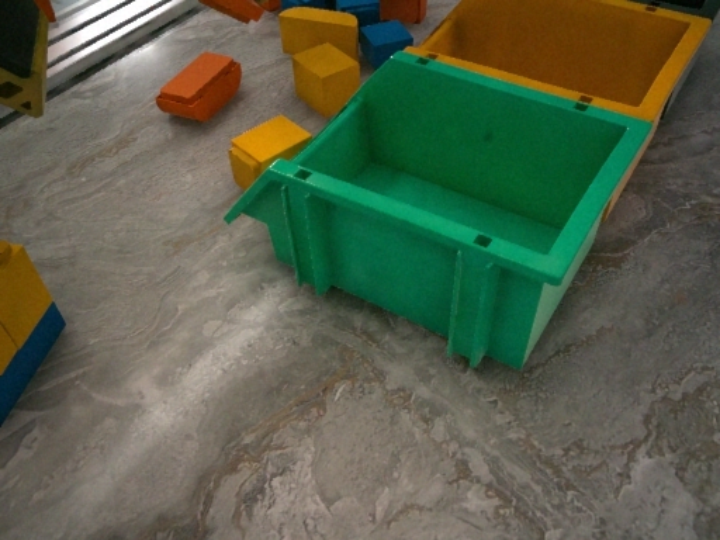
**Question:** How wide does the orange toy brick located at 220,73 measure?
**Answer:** Around 3.8 centimetres

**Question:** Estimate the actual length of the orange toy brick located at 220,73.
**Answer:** Around 6.2 centimetres

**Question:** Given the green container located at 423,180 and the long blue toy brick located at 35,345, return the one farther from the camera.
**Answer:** The green container

